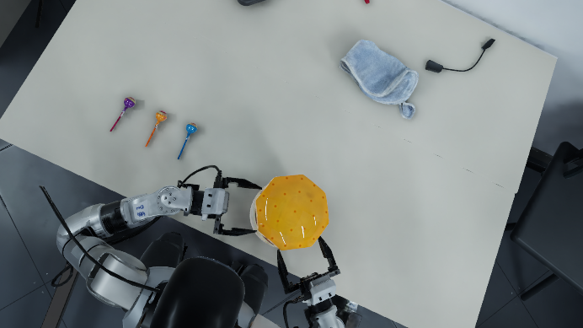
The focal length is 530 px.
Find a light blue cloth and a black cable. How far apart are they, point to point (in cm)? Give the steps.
Light blue cloth: pixel (383, 72), depth ≈ 135.9 cm
Black cable: pixel (489, 44), depth ≈ 144.7 cm
Offset across the image ≈ 31.3 cm
Depth offset = 144.7 − 135.9 = 8.8 cm
Distance = √(offset across the image² + depth offset²) = √(31.3² + 8.8²) = 32.5 cm
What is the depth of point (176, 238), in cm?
144.1
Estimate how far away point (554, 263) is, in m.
1.69
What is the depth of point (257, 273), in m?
1.44
